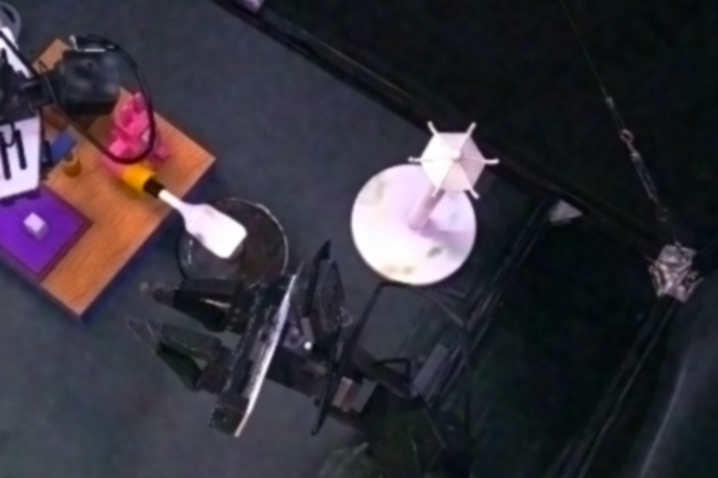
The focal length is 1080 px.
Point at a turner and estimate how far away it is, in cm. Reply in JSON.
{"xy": [200, 218], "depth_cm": 107.1}
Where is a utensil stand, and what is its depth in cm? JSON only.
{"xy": [416, 240], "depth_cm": 118.3}
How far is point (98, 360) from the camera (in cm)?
113.1
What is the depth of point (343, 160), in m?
1.212
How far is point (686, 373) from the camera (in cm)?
105.8
